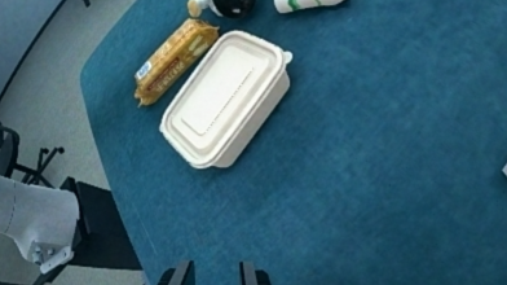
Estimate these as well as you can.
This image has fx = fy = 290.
How much do I need to move up or down, in my own frame, to center the gripper on the beige rectangular container lid? Use millimetres. up by 130
Relative to my gripper, is the gold biscuit packet on the left or the right? left
how far forward must the claw go to be level with the gold biscuit packet
Use millimetres. Number only. 351
Please tell me the depth of the spot at (440, 95) as seen from the camera. Use millimetres. Number only. 282
Is the separation between the spot at (186, 222) and the tool tip below 160 millimetres? no
